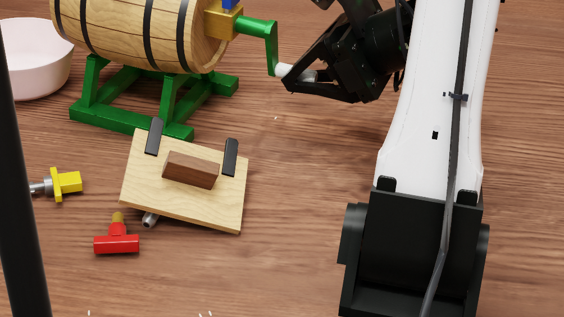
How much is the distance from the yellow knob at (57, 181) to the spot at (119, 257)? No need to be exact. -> approx. 11 cm
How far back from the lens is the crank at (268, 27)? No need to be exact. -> approx. 86 cm
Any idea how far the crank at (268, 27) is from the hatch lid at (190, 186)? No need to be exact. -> approx. 17 cm
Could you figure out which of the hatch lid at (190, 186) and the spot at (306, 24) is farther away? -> the spot at (306, 24)
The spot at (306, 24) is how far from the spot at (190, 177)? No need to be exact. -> approx. 41 cm
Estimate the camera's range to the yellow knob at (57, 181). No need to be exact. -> approx. 83 cm
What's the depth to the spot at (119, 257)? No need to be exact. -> approx. 77 cm
